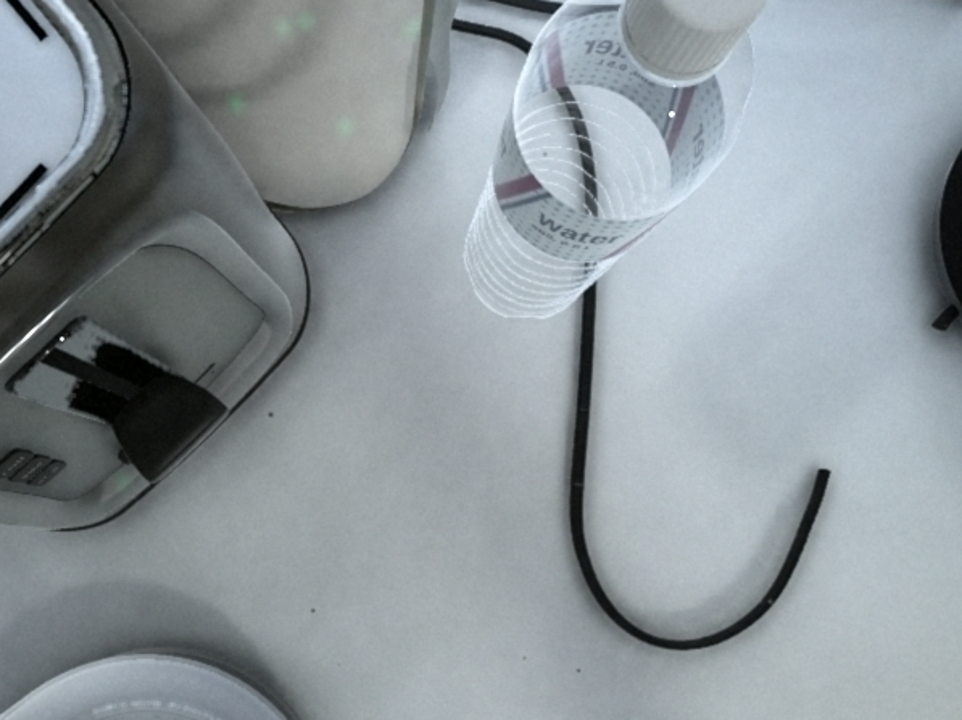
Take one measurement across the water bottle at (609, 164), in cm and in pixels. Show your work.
Actual size ≈ 5.7 cm
Edges: (511, 99), (676, 208)
Apparent size = √((676 − 511)² + (208 − 99)²) = 198 px
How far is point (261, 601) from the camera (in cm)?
33.0
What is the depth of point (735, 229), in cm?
34.7
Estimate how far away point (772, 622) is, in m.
0.34
